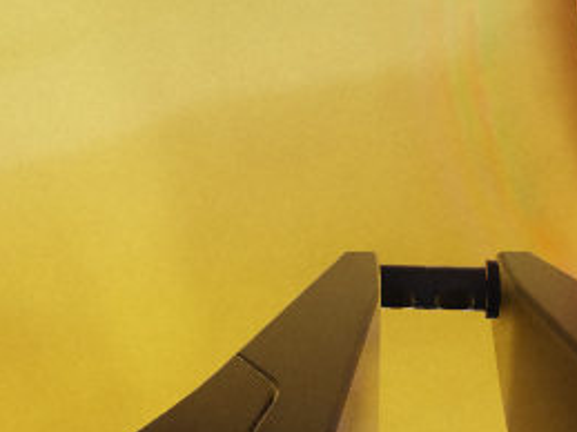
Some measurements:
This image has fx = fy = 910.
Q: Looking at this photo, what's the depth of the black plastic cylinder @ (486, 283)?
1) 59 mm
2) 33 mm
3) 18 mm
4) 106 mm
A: 4) 106 mm
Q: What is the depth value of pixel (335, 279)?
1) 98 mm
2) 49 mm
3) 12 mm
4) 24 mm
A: 1) 98 mm
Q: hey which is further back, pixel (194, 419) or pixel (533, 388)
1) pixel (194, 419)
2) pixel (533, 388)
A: 2) pixel (533, 388)
